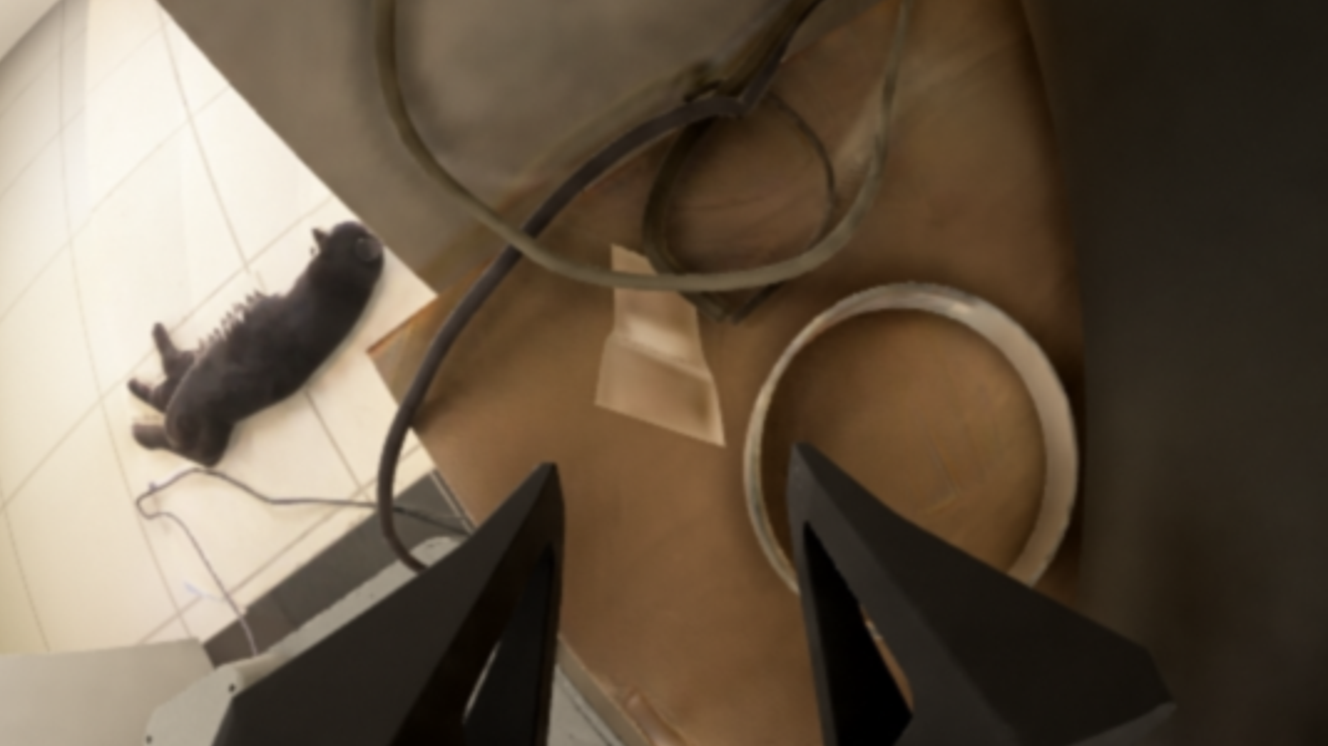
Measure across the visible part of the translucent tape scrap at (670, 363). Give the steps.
True size: about 3.1 cm
Edge pixels: (659, 424), (683, 298)
Size in the image = sqrt((683 - 659)^2 + (424 - 298)^2) = 128 px
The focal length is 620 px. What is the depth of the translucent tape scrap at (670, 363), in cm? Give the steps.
Depth = focal length * true size / size in the image = 620 * 3.1 / 128 = 15.0 cm
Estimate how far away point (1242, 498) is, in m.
0.07
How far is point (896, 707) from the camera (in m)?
0.08
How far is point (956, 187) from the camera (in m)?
0.17
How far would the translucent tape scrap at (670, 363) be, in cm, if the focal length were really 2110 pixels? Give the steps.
Depth = focal length * true size / size in the image = 2110 * 3.1 / 128 = 51.1 cm
